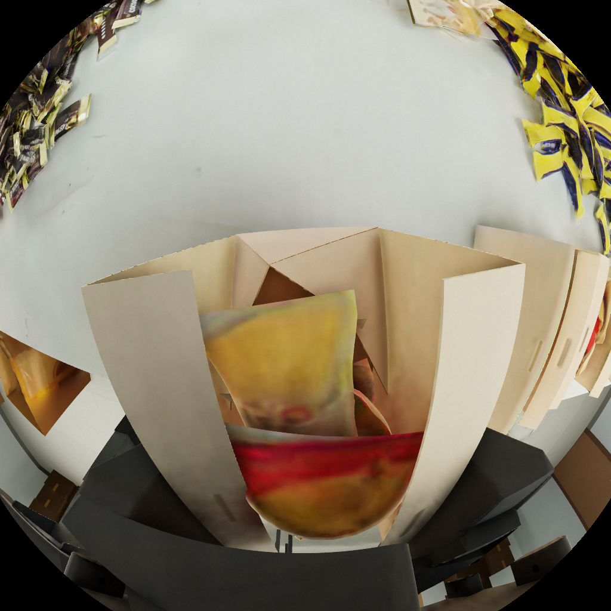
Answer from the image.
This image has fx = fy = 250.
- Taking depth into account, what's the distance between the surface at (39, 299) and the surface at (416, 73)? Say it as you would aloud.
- Four hundred one millimetres
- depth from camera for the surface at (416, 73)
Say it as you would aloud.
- One hundred five millimetres
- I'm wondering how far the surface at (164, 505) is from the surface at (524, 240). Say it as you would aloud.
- One hundred eighty-nine millimetres
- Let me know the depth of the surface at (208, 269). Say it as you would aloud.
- Seventy-one millimetres
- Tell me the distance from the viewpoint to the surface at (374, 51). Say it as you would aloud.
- One hundred millimetres
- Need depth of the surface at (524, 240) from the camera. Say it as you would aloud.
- One hundred millimetres
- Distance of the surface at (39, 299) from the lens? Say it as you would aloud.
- One hundred fifty-nine millimetres
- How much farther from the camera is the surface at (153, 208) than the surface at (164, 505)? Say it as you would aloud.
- One hundred millimetres
